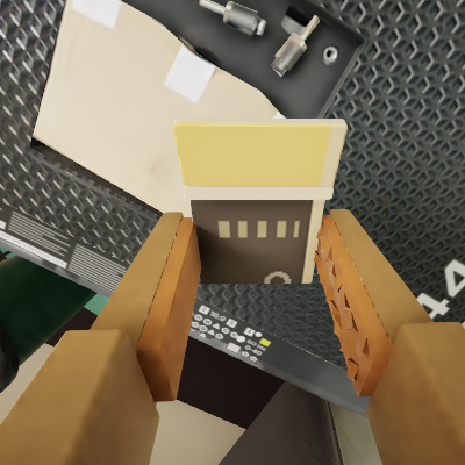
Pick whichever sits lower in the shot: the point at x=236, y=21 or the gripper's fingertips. The gripper's fingertips
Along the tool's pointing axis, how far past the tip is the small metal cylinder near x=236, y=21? 10.2 cm
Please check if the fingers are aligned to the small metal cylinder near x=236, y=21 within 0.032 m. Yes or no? No
